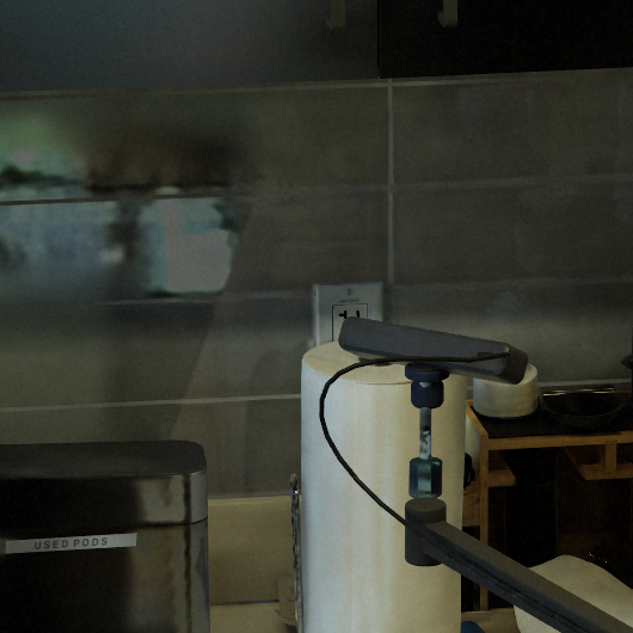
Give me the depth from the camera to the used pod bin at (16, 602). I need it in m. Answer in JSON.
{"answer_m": 4.90}
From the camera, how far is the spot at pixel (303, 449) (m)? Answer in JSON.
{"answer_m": 4.86}
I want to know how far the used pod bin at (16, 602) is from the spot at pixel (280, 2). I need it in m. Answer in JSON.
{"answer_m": 0.63}
